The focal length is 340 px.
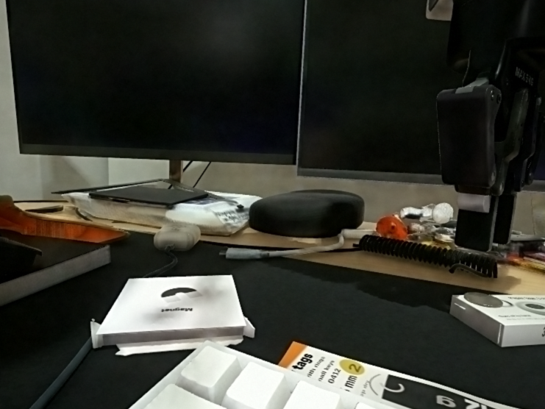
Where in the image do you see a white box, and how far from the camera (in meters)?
(501,327), 0.211 meters

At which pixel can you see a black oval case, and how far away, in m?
(334,215), 0.511 m

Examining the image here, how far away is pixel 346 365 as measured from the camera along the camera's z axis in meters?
0.178

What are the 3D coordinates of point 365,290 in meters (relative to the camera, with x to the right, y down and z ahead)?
(0.083, 0.077, 0.298)

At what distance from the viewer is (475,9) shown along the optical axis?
0.207 metres

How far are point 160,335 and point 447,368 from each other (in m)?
0.166

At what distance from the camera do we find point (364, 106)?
1.750ft

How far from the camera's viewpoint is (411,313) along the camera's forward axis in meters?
0.257

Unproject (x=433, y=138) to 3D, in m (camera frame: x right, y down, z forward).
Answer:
(0.233, -0.095, 0.484)

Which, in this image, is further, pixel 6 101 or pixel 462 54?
pixel 6 101

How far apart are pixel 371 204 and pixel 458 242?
0.550m

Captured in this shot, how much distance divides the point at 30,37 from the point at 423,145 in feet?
2.263

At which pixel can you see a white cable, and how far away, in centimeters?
(248, 252), 37.4 centimeters

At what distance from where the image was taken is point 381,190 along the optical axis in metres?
0.763

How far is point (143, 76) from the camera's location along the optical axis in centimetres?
60.5

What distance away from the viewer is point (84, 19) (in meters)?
0.591

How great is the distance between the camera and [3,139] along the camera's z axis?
32.09 inches

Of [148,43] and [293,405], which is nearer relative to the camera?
[293,405]

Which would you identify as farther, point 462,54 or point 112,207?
point 112,207

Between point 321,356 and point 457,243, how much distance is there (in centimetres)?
12.6
